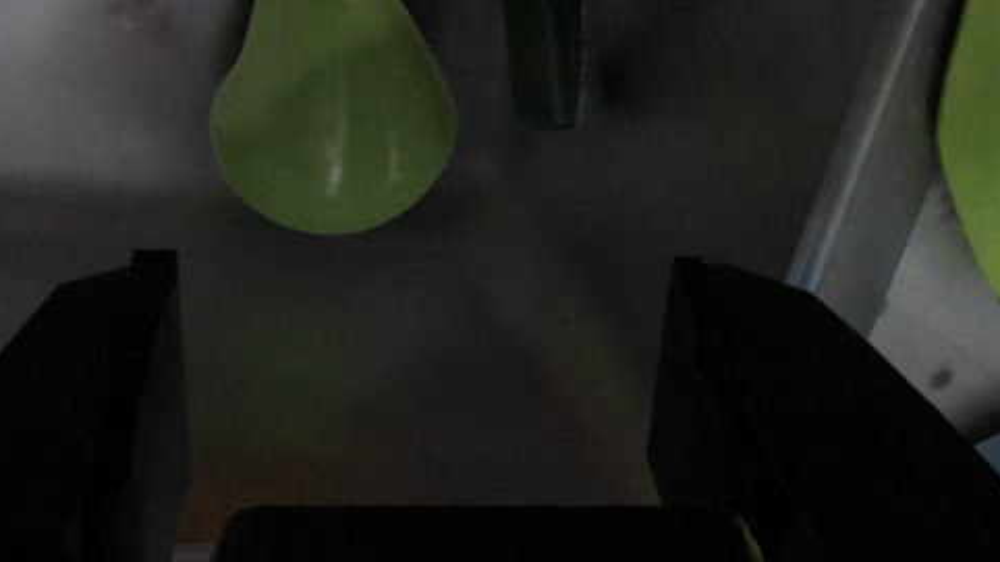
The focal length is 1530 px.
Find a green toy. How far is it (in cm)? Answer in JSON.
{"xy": [291, 108], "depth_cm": 20.2}
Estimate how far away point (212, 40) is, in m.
0.227
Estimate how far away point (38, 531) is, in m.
0.110
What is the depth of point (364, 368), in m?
0.219
